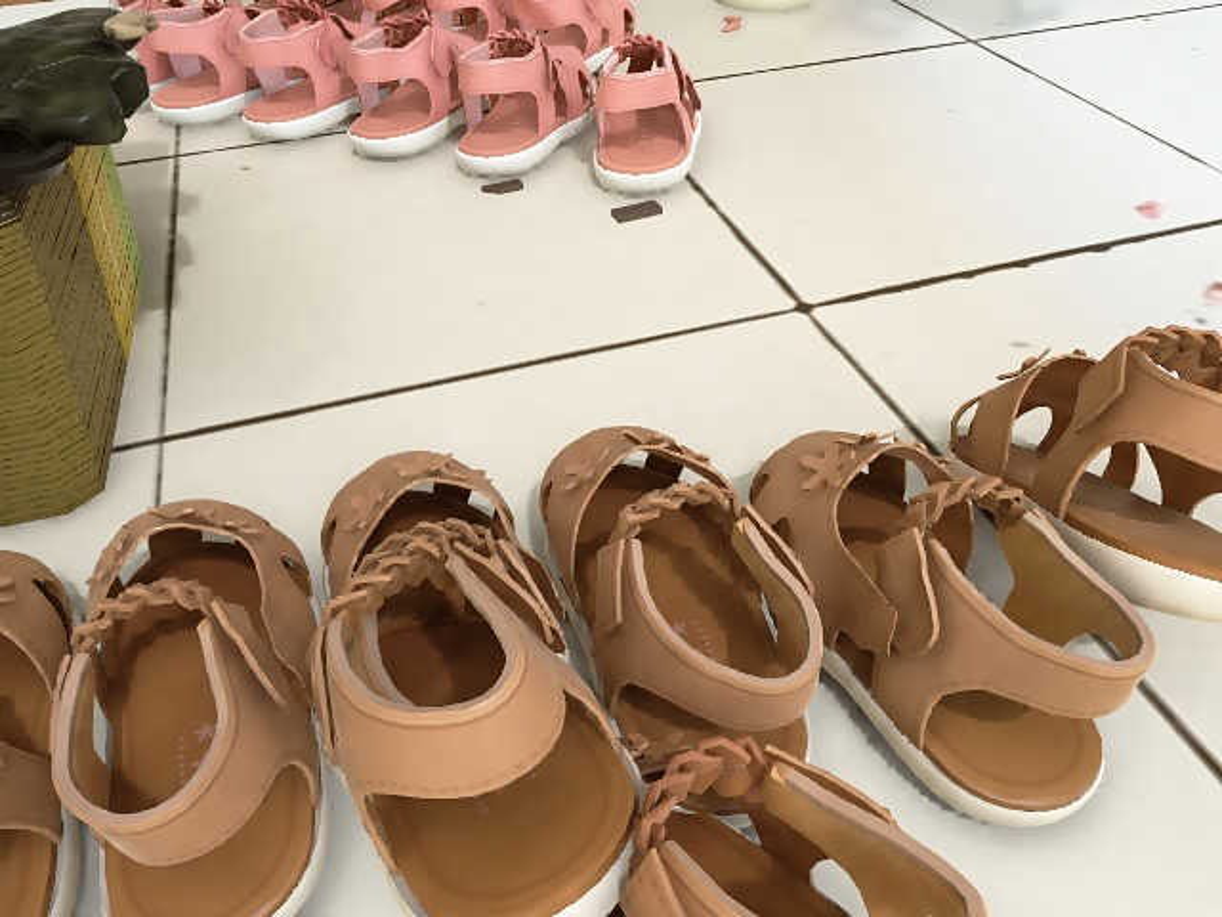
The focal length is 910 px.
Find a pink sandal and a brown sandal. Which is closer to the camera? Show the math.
Pink sandal: pixel (629, 161), depth ≈ 53.7 cm
Brown sandal: pixel (980, 725), depth ≈ 25.8 cm
Depths: 25.8 < 53.7
Answer: brown sandal
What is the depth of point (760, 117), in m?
0.63
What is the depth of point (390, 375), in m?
0.42
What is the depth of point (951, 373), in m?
0.41
